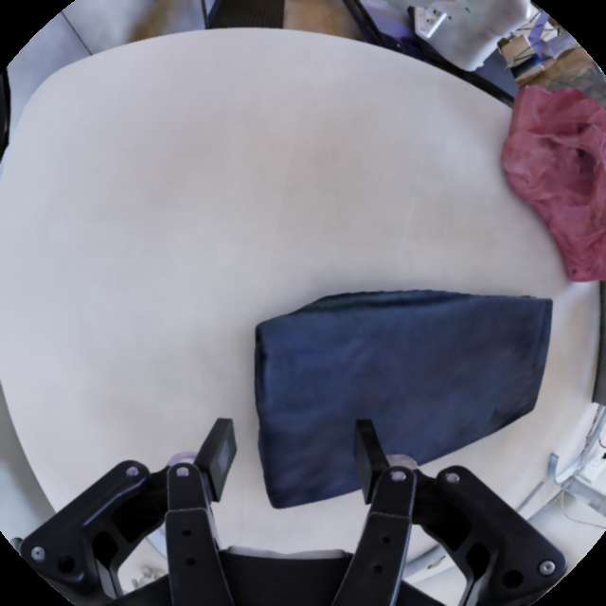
pixel <521, 299> ↔ the dark folded cloth located at <442, 361> distance: 90 mm
distance pixel <98, 293> to pixel <390, 193>: 212 mm
distance camera to the dark folded cloth located at <442, 361>: 145 mm
pixel <448, 231> camera range: 173 mm
